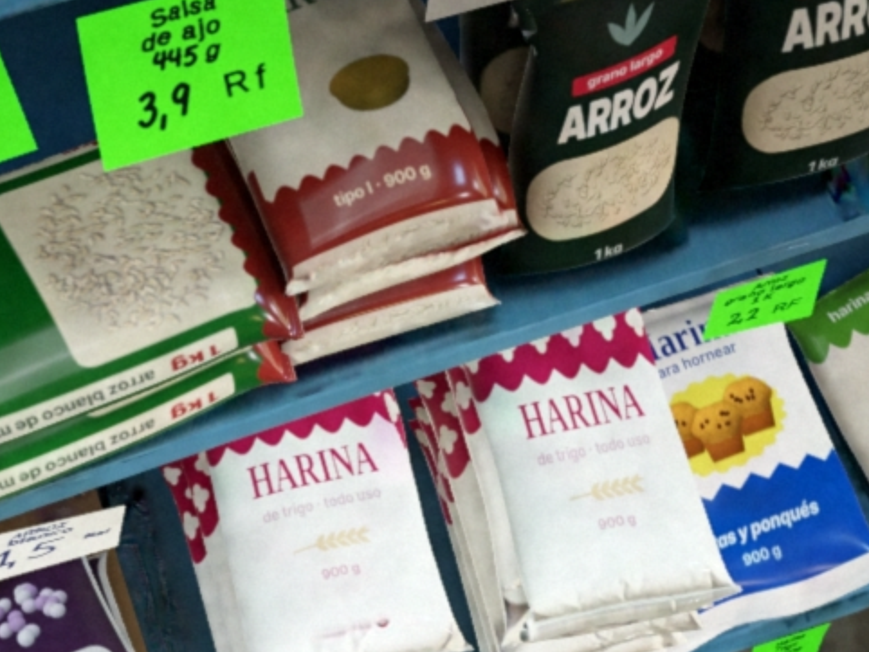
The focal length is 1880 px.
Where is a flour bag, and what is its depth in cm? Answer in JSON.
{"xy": [612, 479], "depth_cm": 121.6}
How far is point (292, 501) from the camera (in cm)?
121.9
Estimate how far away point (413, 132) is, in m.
0.919
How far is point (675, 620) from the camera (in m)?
1.273
